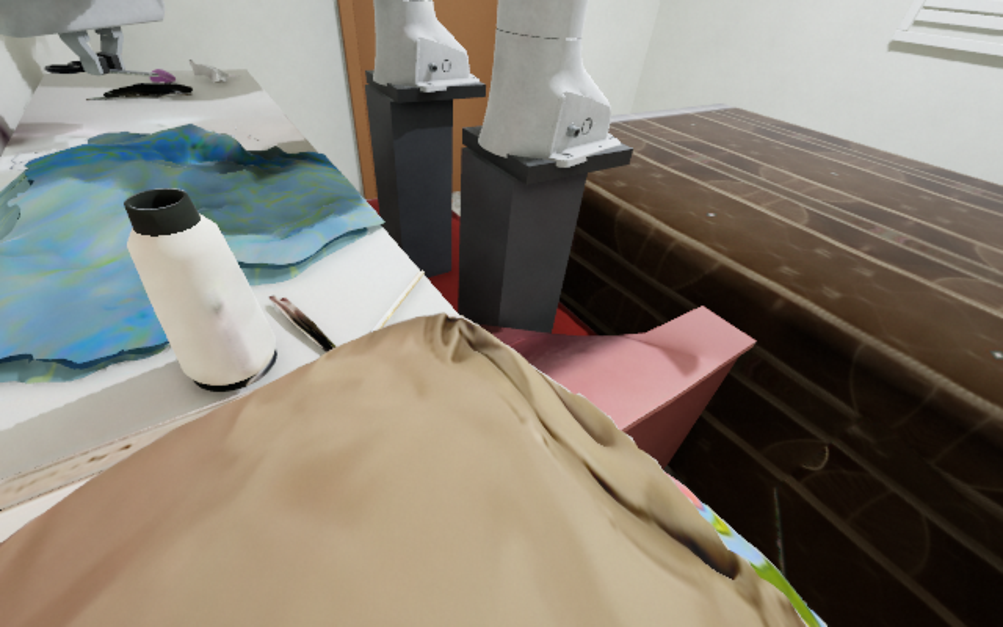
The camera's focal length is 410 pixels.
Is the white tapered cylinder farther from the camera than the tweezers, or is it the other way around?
the tweezers
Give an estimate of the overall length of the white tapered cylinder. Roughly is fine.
5 in
